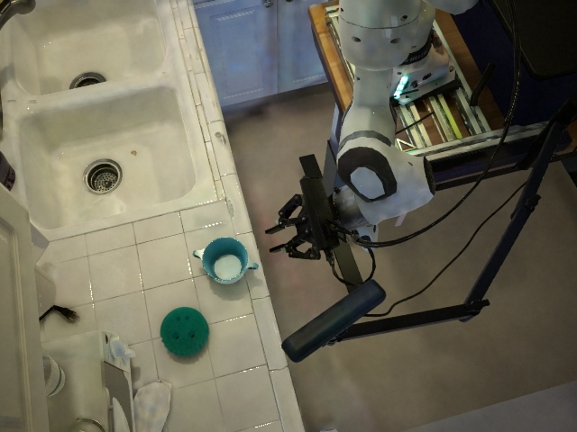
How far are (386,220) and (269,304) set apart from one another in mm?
1172

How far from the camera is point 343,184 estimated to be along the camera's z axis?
176.4cm

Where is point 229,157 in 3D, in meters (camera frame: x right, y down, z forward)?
(-0.145, -0.142, 1.333)

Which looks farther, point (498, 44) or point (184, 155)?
point (184, 155)

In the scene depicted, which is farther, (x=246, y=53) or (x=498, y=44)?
(x=246, y=53)

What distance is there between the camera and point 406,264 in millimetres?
2191

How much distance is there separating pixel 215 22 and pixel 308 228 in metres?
1.129

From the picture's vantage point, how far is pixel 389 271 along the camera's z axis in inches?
85.77

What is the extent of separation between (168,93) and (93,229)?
0.446 meters

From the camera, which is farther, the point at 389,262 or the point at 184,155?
the point at 389,262

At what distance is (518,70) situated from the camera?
0.685m

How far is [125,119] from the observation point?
5.047 ft

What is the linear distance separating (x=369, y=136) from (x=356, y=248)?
134.3 cm

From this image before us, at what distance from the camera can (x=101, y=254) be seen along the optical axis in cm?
123.2

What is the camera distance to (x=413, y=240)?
223.0 cm

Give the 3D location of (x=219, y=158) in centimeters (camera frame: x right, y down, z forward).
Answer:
(-16.9, -14.0, 133.1)

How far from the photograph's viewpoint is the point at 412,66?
1.231 meters
